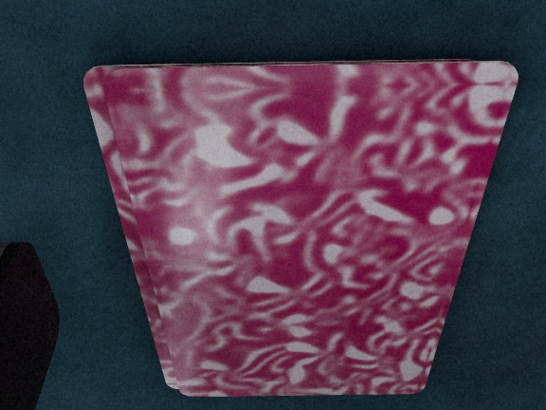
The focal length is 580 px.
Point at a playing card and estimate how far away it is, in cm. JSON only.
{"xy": [312, 269], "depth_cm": 10.7}
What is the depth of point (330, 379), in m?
0.13
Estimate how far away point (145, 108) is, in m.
0.08
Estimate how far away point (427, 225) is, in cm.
9.9
